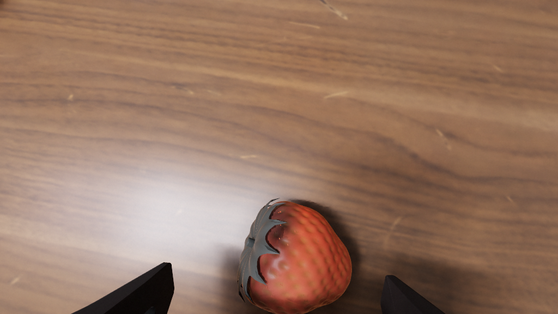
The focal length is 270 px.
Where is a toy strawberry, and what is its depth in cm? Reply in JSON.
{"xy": [292, 260], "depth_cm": 9.7}
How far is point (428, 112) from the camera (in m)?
0.151
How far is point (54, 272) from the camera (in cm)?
14.0
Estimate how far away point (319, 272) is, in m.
0.099
